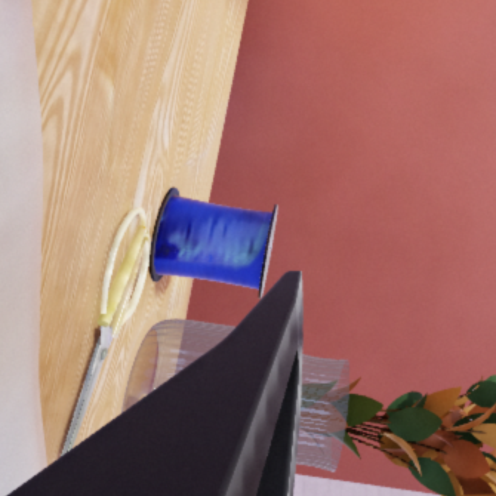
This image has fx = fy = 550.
side shift to align with the blue ribbon spool at [182, 233] (cm; positive means right): -14.4
end effector tip to the bouquet at [425, 436] distance (cm): 44.8
the gold scissors at [122, 282] sideways distance from gripper (cm; positive means right): -16.2
estimated depth of the blue ribbon spool at [182, 233] (cm): 47.6
the gold scissors at [122, 282] z-depth (cm): 38.3
